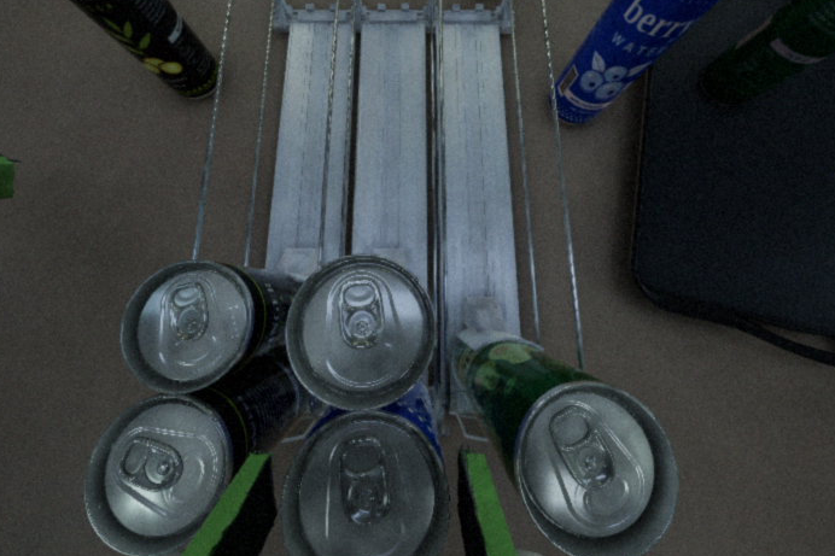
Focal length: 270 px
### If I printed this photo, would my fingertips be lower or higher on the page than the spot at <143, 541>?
higher

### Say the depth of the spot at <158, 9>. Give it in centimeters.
about 20.2 cm

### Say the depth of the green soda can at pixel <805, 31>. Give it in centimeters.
about 20.2 cm

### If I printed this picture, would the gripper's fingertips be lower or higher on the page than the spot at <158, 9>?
lower

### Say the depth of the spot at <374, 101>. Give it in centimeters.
about 26.0 cm

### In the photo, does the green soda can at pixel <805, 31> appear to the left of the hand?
no

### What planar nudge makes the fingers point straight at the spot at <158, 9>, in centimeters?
17.2 cm left and 24.6 cm up

